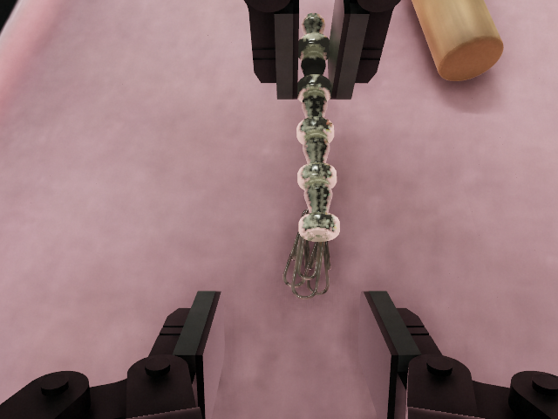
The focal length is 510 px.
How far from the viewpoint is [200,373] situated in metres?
0.11

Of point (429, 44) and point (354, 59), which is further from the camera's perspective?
point (429, 44)

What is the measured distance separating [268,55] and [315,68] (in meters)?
0.02

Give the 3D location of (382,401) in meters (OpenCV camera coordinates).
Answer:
(0.024, 0.045, 0.119)

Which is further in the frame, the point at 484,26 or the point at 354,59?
the point at 484,26

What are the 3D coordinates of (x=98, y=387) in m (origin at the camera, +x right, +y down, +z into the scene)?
(-0.037, 0.037, 0.105)

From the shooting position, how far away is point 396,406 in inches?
4.41

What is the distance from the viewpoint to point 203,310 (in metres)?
0.13

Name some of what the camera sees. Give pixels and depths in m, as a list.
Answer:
- wooden rod (460, 27): 0.194 m
- beaded rod (312, 51): 0.168 m

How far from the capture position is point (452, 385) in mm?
98

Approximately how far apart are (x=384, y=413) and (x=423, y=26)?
0.521 feet

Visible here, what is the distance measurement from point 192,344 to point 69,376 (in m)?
0.03

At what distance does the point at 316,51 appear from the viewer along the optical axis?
6.64 inches

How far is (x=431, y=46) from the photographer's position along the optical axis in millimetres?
207

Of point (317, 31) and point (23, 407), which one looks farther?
point (317, 31)

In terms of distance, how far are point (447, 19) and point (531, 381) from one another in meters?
0.15

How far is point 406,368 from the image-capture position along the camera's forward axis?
11.1cm

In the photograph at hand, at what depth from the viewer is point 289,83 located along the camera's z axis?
158 mm
